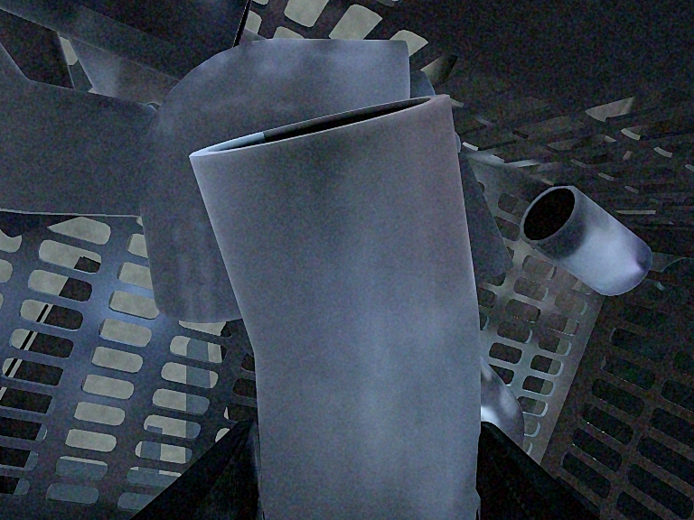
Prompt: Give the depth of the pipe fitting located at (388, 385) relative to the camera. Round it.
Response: 7 centimeters.

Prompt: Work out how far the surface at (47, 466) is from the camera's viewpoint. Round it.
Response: 24 centimeters.

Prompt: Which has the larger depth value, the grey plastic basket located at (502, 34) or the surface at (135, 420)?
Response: The surface at (135, 420).

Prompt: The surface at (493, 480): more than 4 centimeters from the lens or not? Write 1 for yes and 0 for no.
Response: 1

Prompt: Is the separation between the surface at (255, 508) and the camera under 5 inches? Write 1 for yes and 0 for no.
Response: 1

